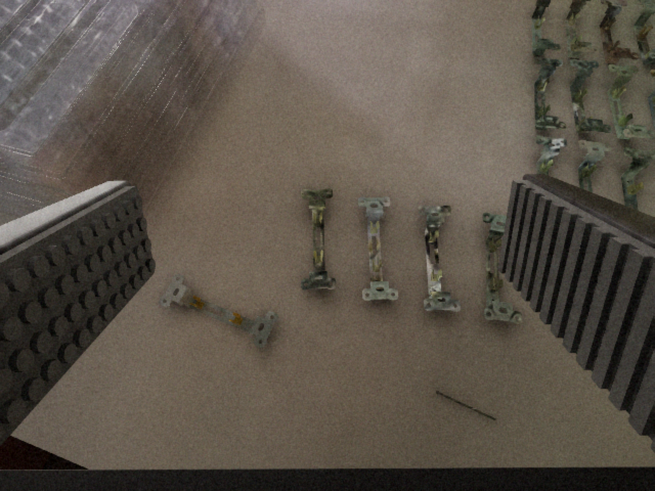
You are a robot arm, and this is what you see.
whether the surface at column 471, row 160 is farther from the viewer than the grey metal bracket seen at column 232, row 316 Yes.
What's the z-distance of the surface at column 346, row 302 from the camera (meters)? 0.365 meters.
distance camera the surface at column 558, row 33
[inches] 19.8 inches.
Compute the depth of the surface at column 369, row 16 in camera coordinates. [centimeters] 52.4 centimeters.
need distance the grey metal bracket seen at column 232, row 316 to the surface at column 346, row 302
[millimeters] 104 millimeters.
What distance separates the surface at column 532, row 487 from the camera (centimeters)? 2.2 centimeters.
